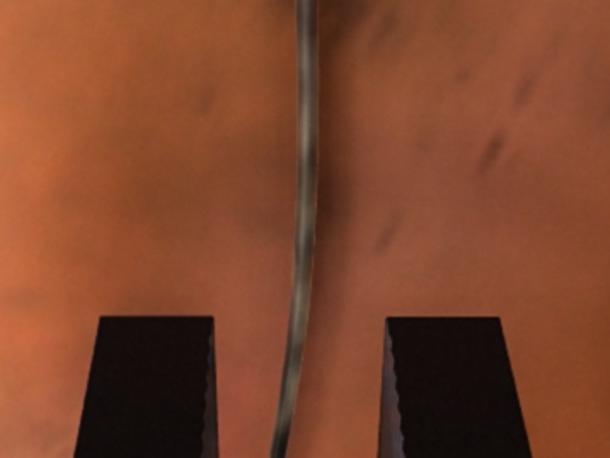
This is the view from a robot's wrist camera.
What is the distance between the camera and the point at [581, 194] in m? About 0.126 m.
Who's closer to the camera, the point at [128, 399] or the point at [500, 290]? Should be the point at [128, 399].
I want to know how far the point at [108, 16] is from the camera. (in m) Estimated at 0.115 m.
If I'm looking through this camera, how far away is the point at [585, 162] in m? About 0.124 m from the camera.
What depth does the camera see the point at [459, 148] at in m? Maybe 0.123 m.
